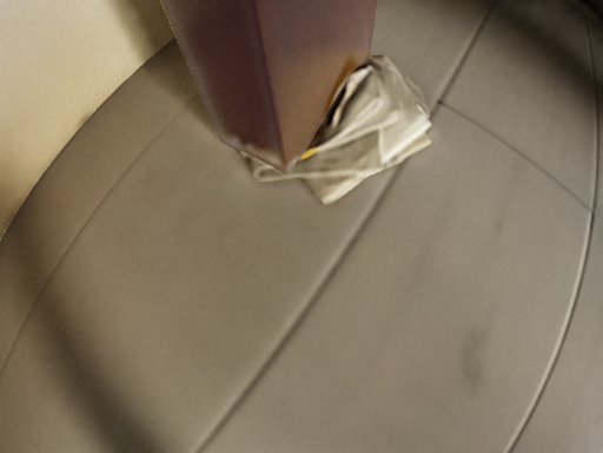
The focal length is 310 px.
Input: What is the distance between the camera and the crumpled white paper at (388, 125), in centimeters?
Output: About 18.4 cm
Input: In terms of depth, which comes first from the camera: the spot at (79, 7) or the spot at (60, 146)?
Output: The spot at (79, 7)
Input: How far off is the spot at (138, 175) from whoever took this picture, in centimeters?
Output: About 19.3 cm
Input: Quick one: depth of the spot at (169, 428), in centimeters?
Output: About 13.7 cm
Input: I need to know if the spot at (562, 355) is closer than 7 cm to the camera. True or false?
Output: False
